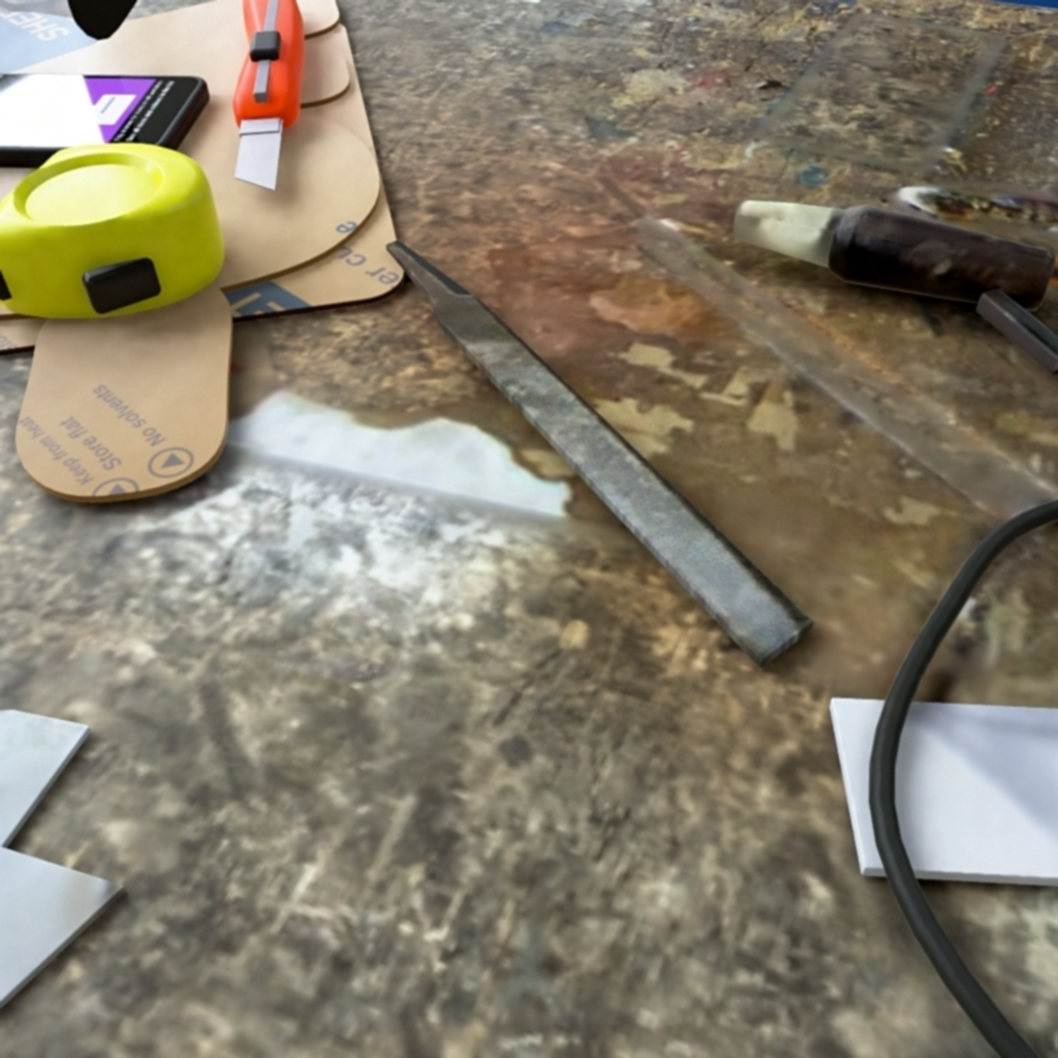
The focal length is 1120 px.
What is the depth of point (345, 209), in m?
0.482
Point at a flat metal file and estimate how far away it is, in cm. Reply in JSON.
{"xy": [596, 443], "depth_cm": 37.1}
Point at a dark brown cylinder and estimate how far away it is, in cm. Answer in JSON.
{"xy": [1005, 283], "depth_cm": 41.0}
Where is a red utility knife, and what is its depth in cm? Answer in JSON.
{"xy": [266, 58], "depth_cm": 54.1}
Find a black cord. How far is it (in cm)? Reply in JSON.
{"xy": [888, 833], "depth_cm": 26.4}
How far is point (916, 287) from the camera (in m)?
0.426
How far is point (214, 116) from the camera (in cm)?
54.9
